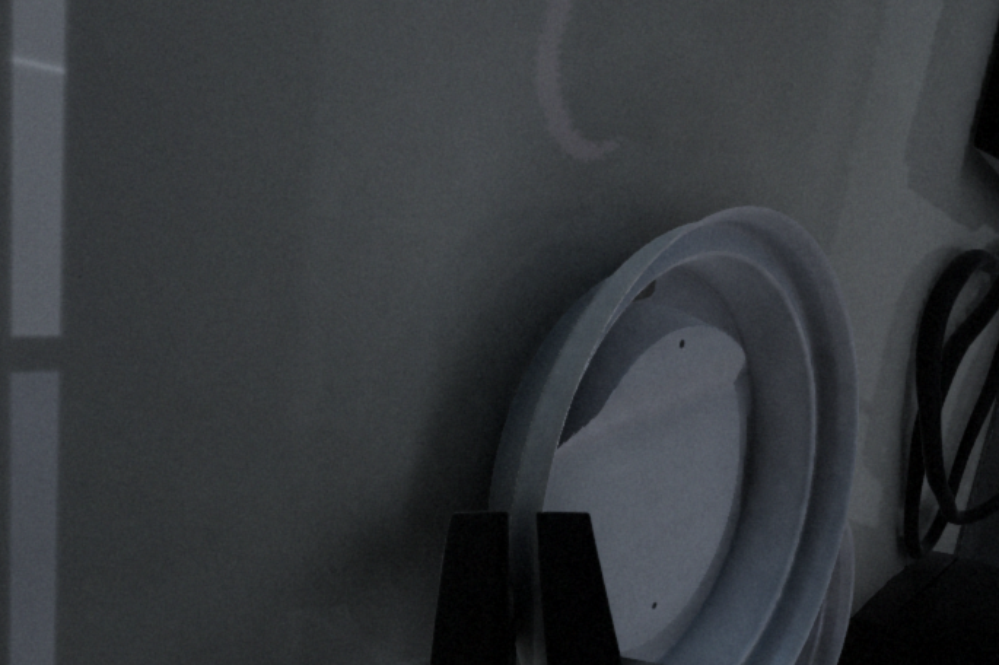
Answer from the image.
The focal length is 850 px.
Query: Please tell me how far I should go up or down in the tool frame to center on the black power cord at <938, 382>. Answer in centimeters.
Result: down 4.2 cm
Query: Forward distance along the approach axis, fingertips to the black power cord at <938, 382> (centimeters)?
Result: ~17.7 cm
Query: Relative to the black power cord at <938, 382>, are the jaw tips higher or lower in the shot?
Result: lower
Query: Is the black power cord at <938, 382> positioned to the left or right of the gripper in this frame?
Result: right
